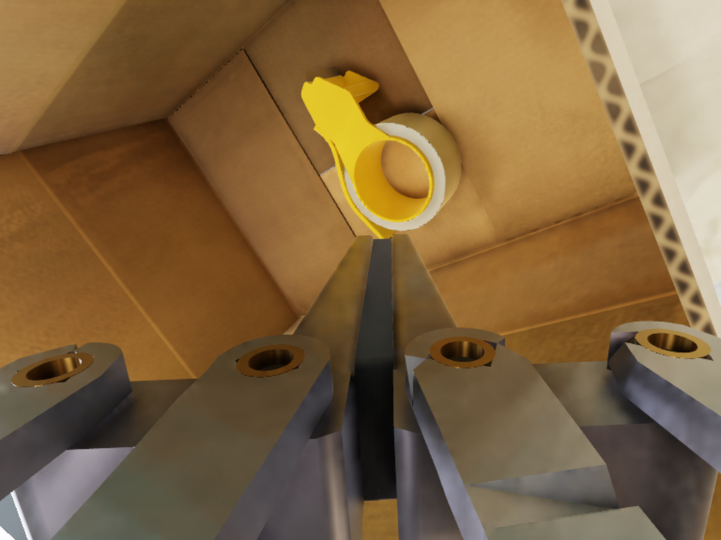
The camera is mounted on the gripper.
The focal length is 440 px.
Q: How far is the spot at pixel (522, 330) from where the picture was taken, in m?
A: The spot at pixel (522, 330) sits about 0.26 metres away.
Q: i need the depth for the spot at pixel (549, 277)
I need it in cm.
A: Approximately 30 centimetres.
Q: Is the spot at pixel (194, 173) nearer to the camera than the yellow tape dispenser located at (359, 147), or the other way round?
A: It looks like the yellow tape dispenser located at (359, 147) is nearer.
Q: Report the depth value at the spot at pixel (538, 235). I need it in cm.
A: Close to 38 centimetres.
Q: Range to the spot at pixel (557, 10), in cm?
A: It's about 31 centimetres away.
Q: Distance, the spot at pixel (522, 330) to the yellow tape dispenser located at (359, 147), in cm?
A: Roughly 21 centimetres.
